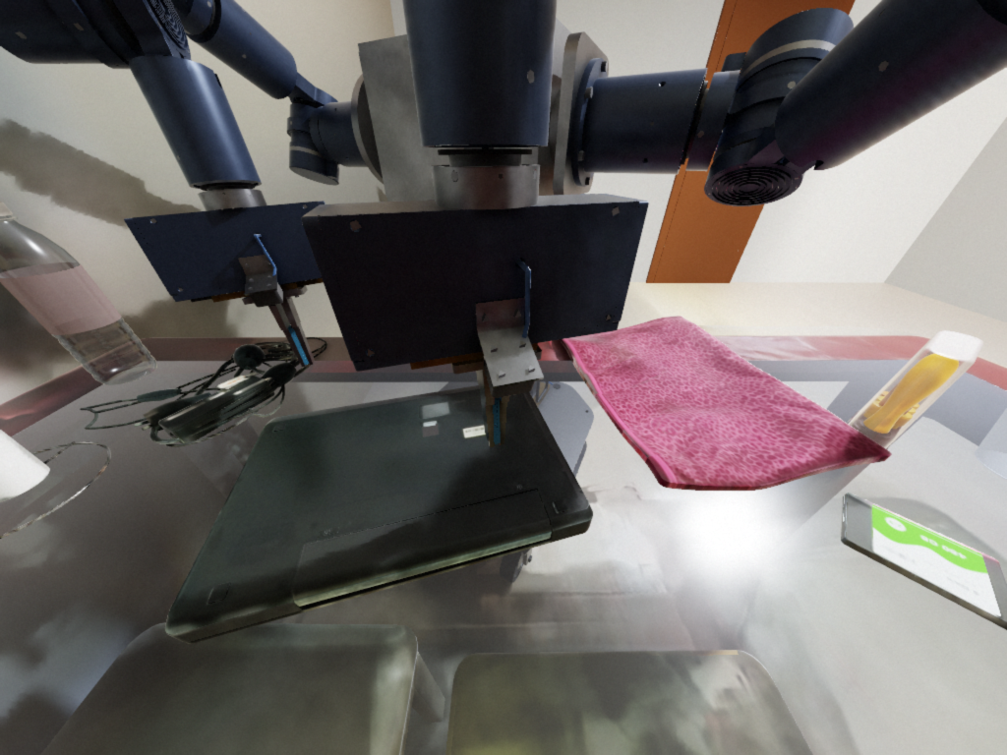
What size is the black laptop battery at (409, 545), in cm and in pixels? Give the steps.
Actual span ≈ 20.7 cm
Edge pixels: (295, 577), (544, 509)
Span in the image = √((544 − 295)² + (577 − 509)²) = 258 px
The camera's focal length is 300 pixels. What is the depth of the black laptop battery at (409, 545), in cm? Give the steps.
Depth = focal length × actual span ÷ span in the image = 300 × 20.7 ÷ 258 = 24.1 cm
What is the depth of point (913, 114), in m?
0.21
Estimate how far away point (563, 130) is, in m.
0.38
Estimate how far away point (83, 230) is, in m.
0.55
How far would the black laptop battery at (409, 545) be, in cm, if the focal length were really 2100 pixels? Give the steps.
Depth = focal length × actual span ÷ span in the image = 2100 × 20.7 ÷ 258 = 168.5 cm
